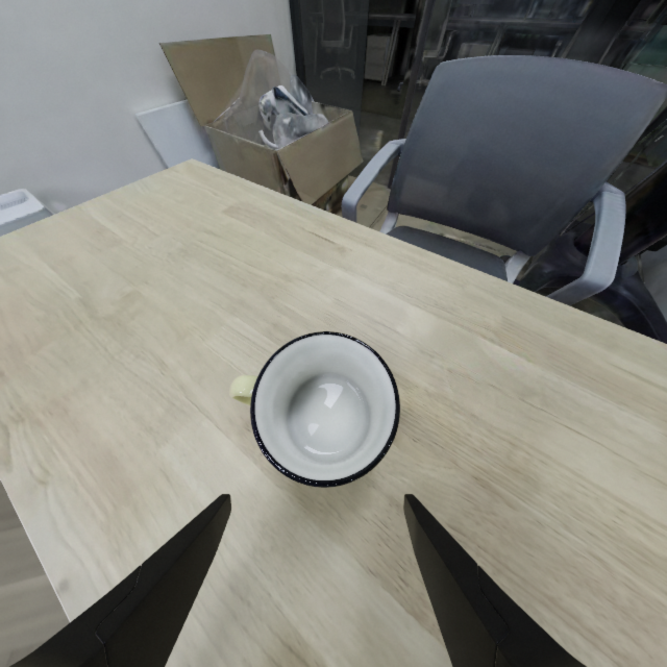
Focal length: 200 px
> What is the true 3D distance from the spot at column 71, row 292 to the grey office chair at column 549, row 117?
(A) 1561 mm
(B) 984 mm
(B)
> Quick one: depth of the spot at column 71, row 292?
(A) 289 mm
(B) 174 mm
(A)
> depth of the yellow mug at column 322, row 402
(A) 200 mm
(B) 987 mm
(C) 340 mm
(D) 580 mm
(A)
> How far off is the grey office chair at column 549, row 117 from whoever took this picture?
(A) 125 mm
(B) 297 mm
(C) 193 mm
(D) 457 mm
(D)
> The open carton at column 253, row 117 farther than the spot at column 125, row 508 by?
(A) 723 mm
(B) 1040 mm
(B)
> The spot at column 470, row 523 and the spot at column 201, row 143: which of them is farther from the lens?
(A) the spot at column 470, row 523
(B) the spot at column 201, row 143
(B)
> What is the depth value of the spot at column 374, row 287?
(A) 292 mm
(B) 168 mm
(A)
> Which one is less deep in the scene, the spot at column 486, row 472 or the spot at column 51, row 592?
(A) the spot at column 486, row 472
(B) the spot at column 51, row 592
(A)
